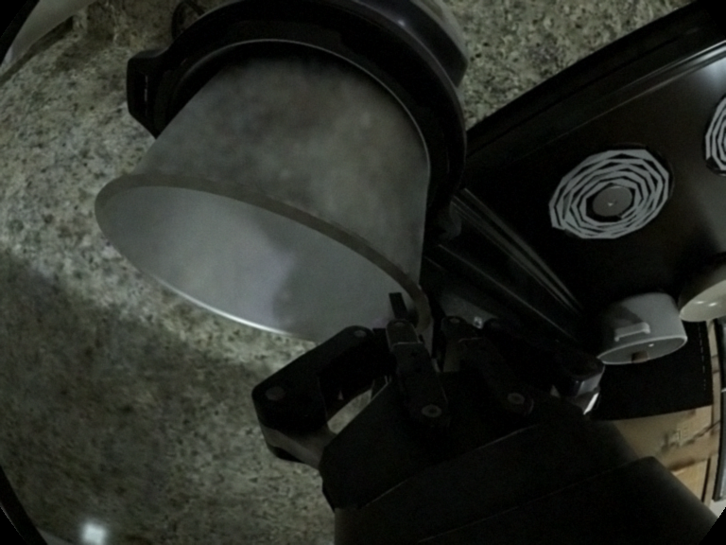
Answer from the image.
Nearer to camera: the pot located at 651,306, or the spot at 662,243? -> spot at 662,243
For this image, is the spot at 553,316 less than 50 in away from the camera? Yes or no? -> Yes
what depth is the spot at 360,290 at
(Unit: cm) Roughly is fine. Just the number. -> 23
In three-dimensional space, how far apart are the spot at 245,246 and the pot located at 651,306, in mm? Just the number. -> 747
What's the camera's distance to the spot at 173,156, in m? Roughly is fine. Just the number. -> 0.08
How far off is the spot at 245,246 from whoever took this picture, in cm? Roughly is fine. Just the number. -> 25
